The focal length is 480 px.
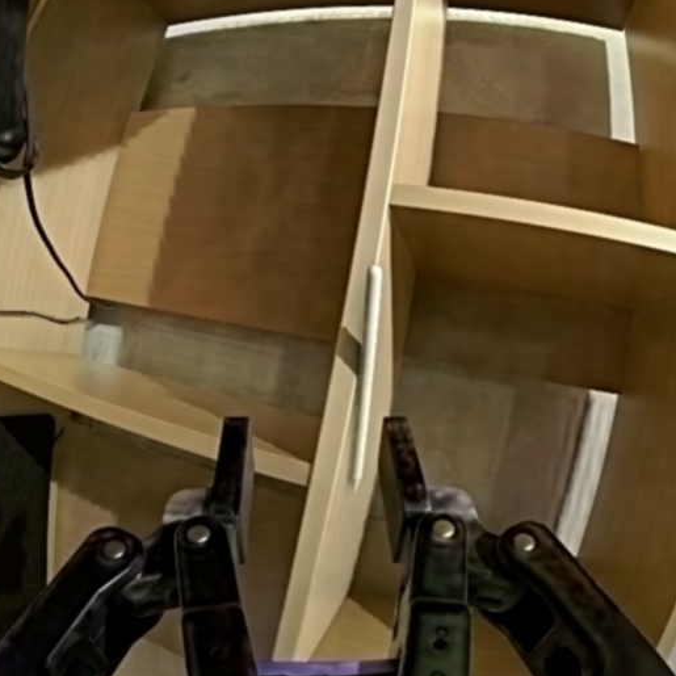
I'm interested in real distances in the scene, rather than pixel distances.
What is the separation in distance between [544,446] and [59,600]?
56.6 cm

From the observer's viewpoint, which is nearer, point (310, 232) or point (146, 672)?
point (310, 232)

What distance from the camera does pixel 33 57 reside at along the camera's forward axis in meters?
0.447

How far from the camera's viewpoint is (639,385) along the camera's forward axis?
0.422 m

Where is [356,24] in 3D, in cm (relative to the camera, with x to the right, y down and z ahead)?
(3.7, -48.5, 63.6)

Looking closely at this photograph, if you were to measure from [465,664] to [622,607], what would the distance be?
376mm

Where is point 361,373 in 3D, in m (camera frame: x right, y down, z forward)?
(0.015, 0.023, 0.306)

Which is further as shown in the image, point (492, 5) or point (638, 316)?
point (492, 5)

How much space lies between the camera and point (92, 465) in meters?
0.623

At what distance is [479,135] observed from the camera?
52.6 centimetres

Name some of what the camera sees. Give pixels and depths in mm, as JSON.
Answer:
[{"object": "white stylus", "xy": [372, 294], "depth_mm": 281}]

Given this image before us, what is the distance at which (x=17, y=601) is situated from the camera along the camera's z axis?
546 mm

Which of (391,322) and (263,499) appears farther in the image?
(263,499)

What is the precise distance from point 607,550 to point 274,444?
1.135 feet

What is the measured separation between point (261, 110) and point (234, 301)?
26.5cm

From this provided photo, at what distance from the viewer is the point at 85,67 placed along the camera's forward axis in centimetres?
53.8

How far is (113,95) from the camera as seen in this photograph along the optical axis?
60.8 centimetres

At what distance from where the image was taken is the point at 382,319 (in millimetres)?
365
